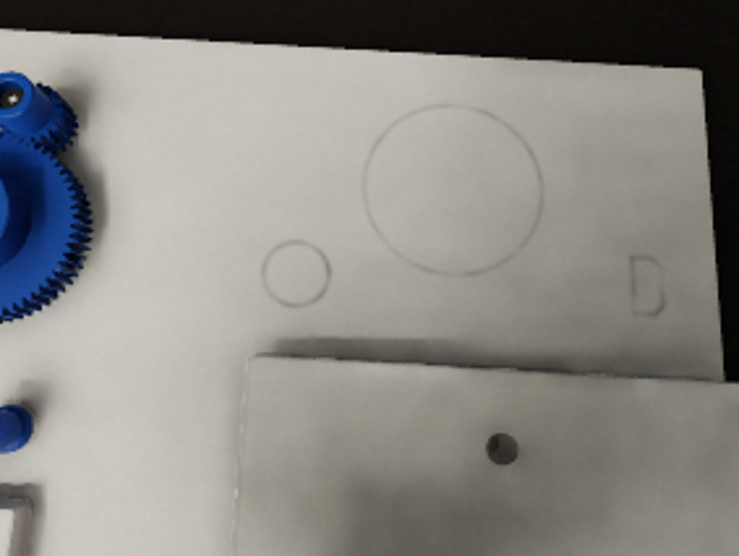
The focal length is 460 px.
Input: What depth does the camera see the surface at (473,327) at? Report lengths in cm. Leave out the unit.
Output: 15.5
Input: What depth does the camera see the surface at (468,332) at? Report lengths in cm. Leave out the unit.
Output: 15.4
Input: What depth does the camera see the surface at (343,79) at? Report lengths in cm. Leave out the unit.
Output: 16.8
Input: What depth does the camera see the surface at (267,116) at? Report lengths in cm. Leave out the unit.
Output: 16.2
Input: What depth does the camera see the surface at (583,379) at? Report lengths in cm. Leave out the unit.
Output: 14.1
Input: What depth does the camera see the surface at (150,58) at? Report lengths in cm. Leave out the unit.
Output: 16.1
